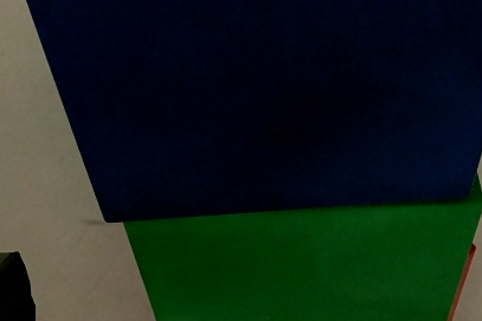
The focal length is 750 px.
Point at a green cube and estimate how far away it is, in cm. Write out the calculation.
Position in the image: (340, 309)
Endpoints: (150, 305), (466, 262)
Size in pixels = √((466 − 150)² + (305 − 262)²) = 319 px
Actual size ≈ 5.0 cm
Depth = focal length × actual size ÷ size in pixels = 750 × 5.0 ÷ 319 = 11.8 cm
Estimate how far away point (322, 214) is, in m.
0.10
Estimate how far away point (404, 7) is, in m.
0.08
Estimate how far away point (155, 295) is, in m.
0.12
